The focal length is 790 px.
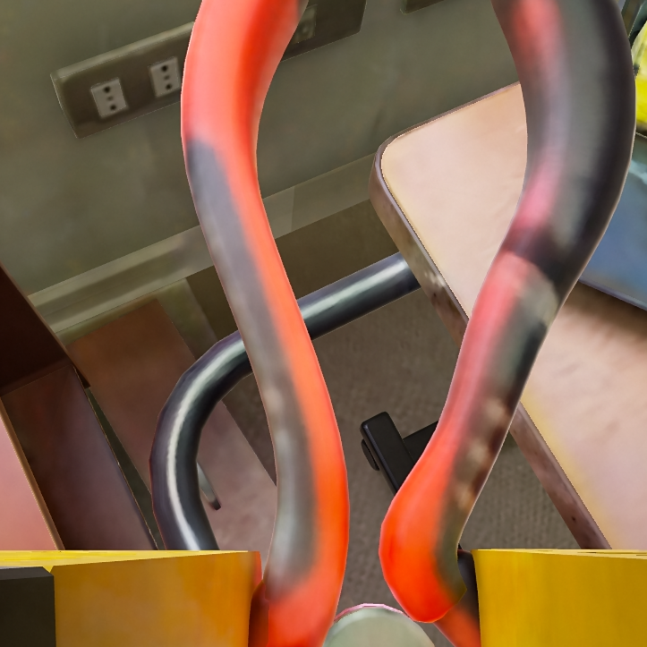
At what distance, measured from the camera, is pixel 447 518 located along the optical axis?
0.082m

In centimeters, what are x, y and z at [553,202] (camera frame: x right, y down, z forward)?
(2.7, -1.4, 9.2)

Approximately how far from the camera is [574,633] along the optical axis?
2.09 inches

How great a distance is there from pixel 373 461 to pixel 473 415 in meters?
0.810

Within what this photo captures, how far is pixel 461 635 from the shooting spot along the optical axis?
0.266 ft

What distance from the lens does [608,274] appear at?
213 millimetres

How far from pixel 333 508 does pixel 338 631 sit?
0.47 inches

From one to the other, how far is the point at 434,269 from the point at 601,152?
0.135m

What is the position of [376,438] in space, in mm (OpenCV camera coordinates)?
(56, 123, 845)

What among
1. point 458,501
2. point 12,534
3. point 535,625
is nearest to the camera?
point 535,625

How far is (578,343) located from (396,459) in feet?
2.065

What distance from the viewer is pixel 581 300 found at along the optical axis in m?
0.229

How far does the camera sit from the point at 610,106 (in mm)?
95

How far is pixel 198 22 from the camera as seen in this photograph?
0.096 m

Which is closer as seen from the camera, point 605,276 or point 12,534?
point 605,276

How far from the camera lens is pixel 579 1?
9.7cm

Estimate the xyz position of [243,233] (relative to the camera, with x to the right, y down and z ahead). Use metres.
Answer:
(-0.009, -0.010, 0.089)

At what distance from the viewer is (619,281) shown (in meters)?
0.213

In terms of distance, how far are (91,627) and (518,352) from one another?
63 millimetres

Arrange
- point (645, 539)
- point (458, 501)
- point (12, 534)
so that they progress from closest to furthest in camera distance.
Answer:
1. point (458, 501)
2. point (645, 539)
3. point (12, 534)

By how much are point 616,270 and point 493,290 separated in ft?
0.452

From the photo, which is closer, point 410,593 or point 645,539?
point 410,593

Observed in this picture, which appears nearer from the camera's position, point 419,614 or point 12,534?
point 419,614
